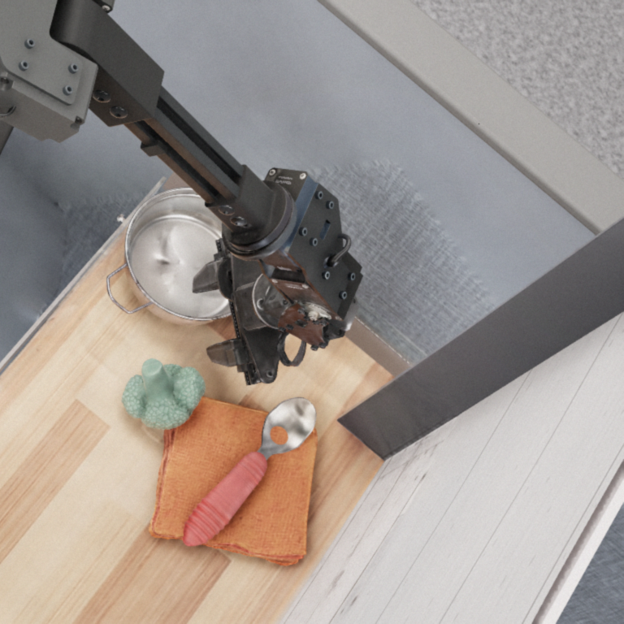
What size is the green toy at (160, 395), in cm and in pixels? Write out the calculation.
True span ≈ 4.7 cm
Edges: (143, 423), (180, 366)
Apparent span = √((180 − 143)² + (423 − 366)²) = 68 px
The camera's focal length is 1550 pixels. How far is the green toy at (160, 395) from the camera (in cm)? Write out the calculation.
Distance from the camera = focal length × true span ÷ apparent span = 1550 × 4.7 ÷ 68 = 107.1 cm
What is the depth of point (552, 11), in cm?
215.0
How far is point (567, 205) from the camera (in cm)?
95.9
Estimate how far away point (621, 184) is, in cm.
97.5
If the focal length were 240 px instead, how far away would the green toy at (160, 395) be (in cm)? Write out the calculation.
Distance from the camera = focal length × true span ÷ apparent span = 240 × 4.7 ÷ 68 = 16.6 cm
